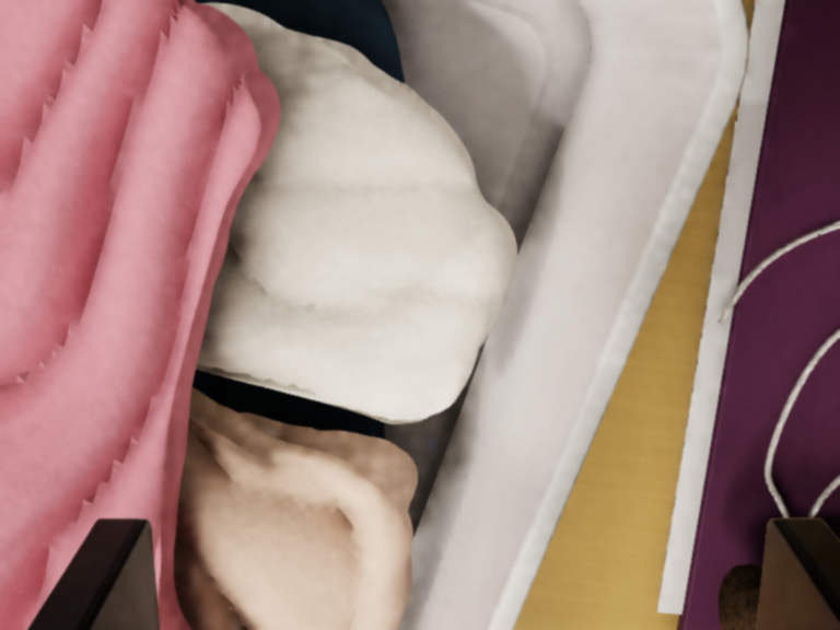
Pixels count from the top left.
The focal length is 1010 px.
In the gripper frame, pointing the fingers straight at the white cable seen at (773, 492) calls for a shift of 128 millimetres to the right and 100 millimetres down.
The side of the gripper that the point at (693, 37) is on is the right.
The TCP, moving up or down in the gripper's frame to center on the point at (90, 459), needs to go 35 millimetres down.
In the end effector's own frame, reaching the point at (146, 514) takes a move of 76 millimetres to the left, 51 millimetres down and 106 millimetres forward.
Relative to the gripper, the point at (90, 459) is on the left.
